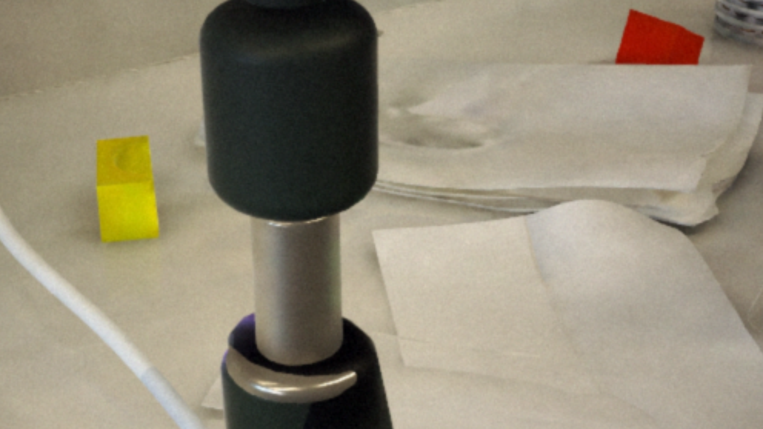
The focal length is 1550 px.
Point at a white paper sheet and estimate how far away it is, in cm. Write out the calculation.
Pixel: (683, 322)
Opposite edges: (410, 365), (749, 332)
Span in the image = √((749 − 410)² + (365 − 332)²) = 341 px
Physical span ≈ 15.3 cm
Distance = focal length × physical span ÷ span in the image = 1550 × 15.3 ÷ 341 = 69.5 cm
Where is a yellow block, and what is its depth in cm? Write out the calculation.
Pixel: (117, 222)
Opposite edges: (96, 191), (153, 186)
Span in the image = √((153 − 96)² + (191 − 186)²) = 57 px
Physical span ≈ 2.9 cm
Distance = focal length × physical span ÷ span in the image = 1550 × 2.9 ÷ 57 = 78.9 cm
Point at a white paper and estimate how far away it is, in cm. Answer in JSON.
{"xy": [566, 419], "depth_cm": 62.5}
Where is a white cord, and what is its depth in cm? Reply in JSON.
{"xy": [146, 372], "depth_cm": 55.5}
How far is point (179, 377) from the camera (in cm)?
67.8
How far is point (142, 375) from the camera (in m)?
0.555
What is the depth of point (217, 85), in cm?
23.6
